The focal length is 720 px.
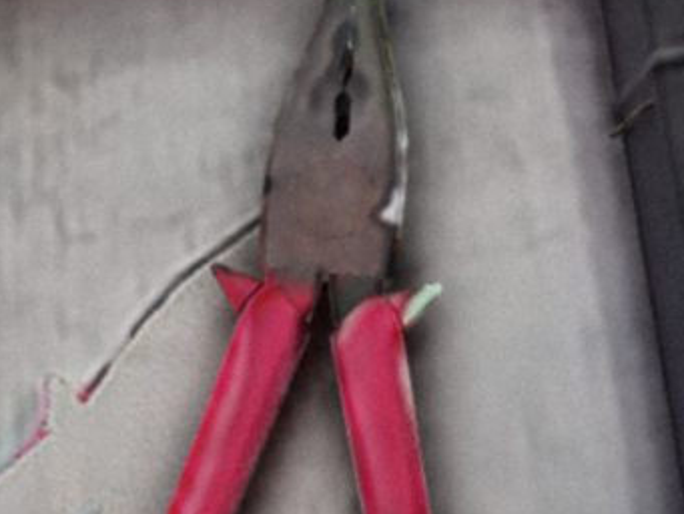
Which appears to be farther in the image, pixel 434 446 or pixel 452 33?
pixel 452 33

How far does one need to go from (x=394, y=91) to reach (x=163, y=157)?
2.07 inches

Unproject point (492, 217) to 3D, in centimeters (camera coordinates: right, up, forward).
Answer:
(3.3, 0.8, 15.8)

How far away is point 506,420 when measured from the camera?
0.148 metres

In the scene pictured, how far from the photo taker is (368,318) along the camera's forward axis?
13.8 cm

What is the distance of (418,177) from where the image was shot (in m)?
0.160

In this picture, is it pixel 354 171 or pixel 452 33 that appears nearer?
pixel 354 171

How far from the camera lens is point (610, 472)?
146 mm

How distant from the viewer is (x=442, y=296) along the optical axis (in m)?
0.154

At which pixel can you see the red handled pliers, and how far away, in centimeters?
[315,217], 14.3 centimeters

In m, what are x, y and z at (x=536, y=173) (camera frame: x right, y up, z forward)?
(0.043, 0.018, 0.160)

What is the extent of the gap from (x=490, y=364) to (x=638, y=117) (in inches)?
2.33

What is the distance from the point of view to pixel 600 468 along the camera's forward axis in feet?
0.478

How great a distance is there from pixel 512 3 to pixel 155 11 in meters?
0.082

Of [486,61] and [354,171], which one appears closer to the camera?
[354,171]

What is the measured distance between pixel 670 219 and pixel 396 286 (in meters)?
0.055

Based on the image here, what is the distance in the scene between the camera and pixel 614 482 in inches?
5.72

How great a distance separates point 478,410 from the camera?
0.148 m
